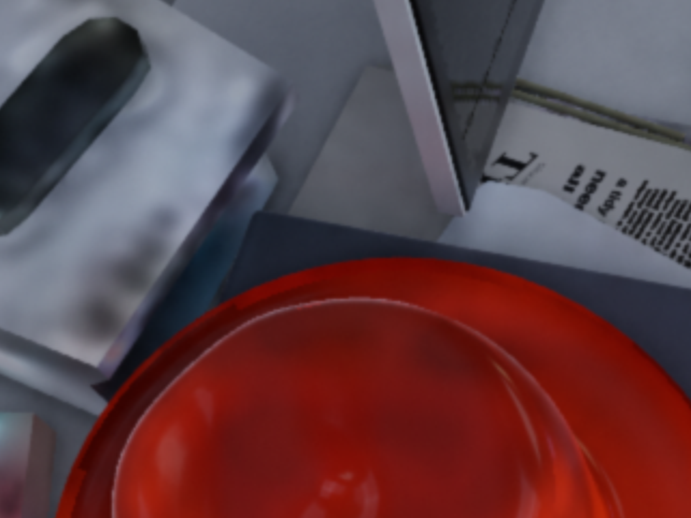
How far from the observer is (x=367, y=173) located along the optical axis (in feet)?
2.06

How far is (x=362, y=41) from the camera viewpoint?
2.215ft

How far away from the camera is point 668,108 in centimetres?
61.7

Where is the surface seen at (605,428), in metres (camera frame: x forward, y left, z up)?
(0.512, -0.105, -0.069)

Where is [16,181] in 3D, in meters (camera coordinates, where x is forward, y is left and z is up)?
(0.537, 0.146, 0.034)

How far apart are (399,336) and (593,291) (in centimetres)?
13.7

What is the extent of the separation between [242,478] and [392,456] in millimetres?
53

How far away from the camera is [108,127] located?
55.6cm

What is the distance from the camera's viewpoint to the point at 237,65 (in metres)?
0.56

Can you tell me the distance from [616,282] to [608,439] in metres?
0.07

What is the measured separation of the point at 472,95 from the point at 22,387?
0.27 meters

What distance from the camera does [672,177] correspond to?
1.945ft

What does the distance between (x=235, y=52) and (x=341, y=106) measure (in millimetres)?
109

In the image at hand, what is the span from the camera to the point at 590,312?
522 mm

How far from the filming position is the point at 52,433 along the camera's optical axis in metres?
0.60

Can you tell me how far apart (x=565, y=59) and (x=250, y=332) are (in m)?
0.27

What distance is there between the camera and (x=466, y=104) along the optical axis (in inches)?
20.67

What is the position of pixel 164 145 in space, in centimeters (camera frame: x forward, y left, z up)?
(54.4, 8.1, 5.1)
